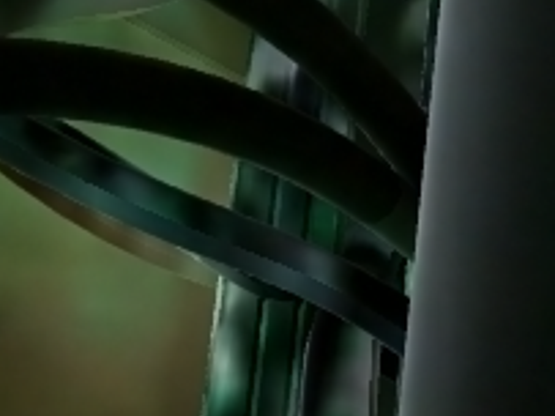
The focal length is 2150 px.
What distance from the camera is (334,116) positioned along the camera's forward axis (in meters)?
0.273

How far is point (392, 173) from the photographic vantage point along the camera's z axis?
0.198 m

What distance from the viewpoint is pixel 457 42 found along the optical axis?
0.305 ft

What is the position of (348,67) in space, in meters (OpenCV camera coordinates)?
(0.006, -0.013, 0.197)

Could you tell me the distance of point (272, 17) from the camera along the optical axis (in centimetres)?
18.9

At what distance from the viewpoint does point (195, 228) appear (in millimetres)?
232

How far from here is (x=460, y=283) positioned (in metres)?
0.086

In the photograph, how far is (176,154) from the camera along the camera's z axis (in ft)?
1.028

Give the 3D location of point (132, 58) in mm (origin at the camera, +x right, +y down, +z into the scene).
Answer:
(-11, -12, 169)

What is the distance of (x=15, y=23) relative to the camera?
264 mm

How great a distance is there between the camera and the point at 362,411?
0.246 metres
